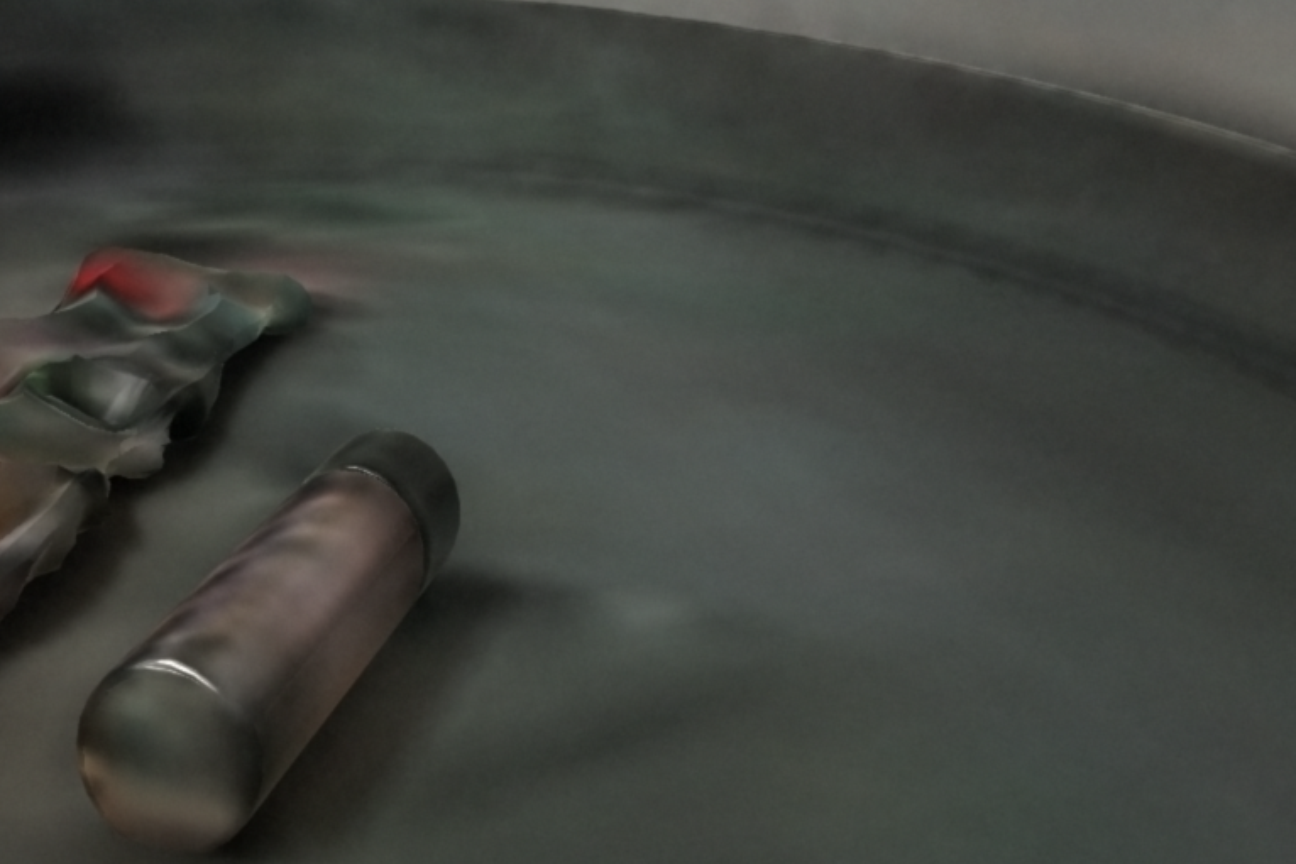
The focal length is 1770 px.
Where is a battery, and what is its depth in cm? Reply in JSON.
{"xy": [330, 587], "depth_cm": 13.7}
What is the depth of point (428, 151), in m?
0.274
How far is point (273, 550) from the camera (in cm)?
13.7
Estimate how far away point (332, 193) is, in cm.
26.6
